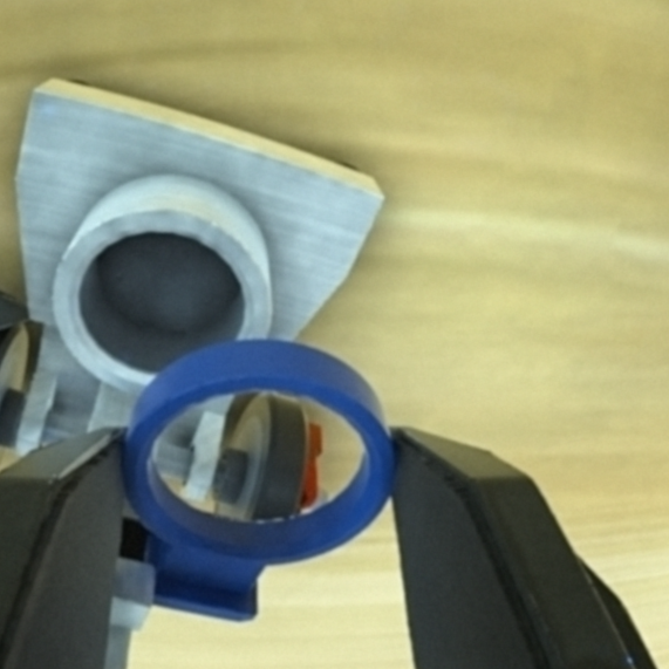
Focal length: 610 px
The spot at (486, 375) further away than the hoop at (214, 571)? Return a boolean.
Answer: true
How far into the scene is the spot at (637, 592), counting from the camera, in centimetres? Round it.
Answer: 27 centimetres
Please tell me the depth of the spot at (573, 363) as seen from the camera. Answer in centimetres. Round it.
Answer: 18 centimetres
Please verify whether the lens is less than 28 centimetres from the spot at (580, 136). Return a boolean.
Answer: true
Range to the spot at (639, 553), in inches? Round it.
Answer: 10 inches
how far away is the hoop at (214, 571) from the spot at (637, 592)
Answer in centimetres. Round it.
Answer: 27 centimetres
